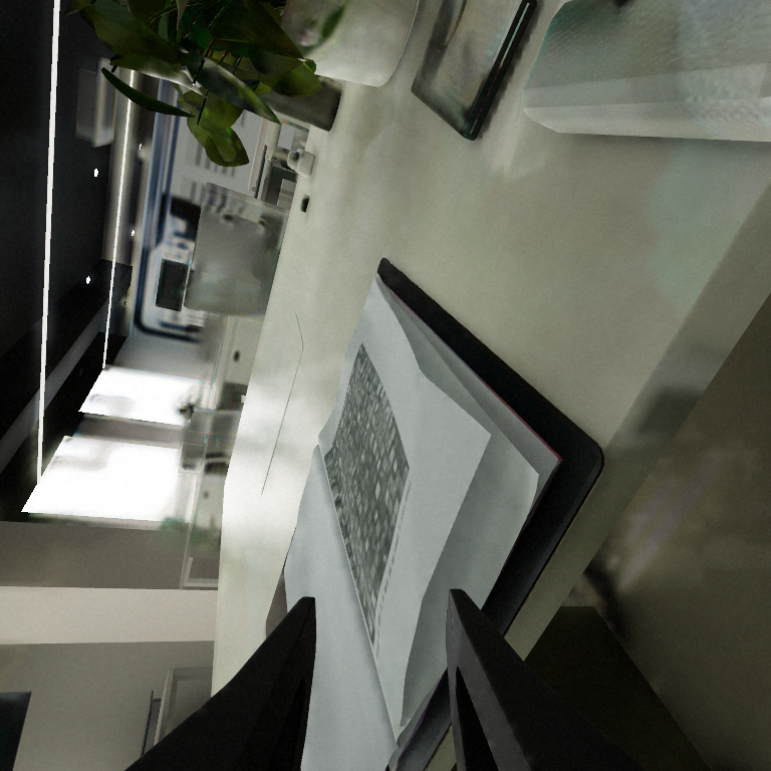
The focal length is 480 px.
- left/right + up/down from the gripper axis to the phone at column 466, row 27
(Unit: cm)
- right 5.5 centimetres, up 20.9 centimetres
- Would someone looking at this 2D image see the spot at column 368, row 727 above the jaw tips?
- no
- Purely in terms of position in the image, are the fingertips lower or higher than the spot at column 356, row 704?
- higher
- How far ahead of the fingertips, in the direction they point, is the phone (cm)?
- ~30.6 centimetres
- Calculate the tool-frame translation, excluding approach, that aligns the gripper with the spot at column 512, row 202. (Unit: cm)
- right 6.8 centimetres, up 9.3 centimetres
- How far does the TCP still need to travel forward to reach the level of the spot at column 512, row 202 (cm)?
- ~18.9 centimetres
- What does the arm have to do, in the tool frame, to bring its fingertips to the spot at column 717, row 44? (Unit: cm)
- right 8.4 centimetres, up 12.5 centimetres, forward 5.7 centimetres
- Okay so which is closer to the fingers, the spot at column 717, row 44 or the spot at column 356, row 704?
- the spot at column 717, row 44
